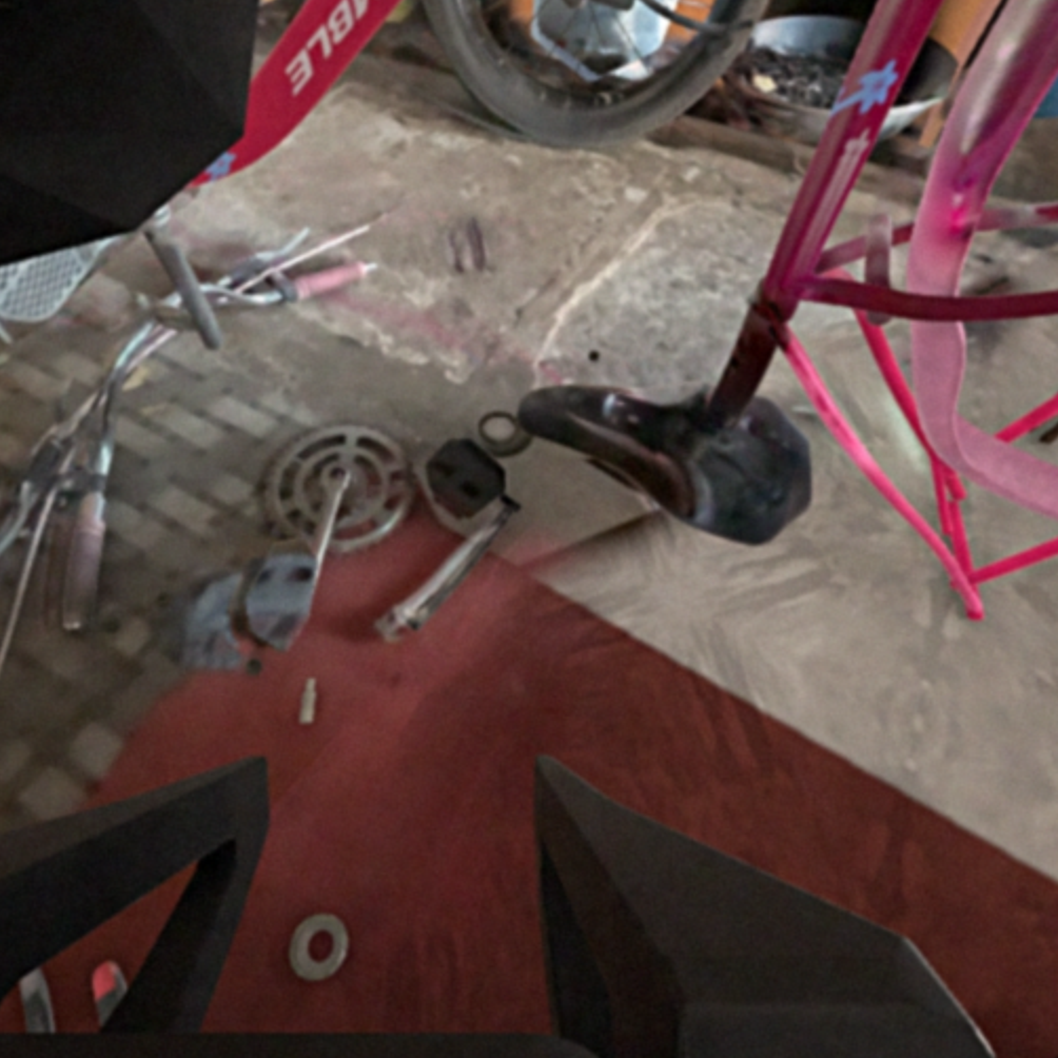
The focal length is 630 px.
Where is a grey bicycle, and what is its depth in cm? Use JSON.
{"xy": [468, 32], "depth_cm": 92.1}
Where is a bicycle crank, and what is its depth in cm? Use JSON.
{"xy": [471, 475], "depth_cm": 58.2}
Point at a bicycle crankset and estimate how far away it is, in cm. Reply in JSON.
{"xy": [283, 576], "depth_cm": 49.3}
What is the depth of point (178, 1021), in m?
0.08
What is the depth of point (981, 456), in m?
0.51
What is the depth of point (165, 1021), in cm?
8.2
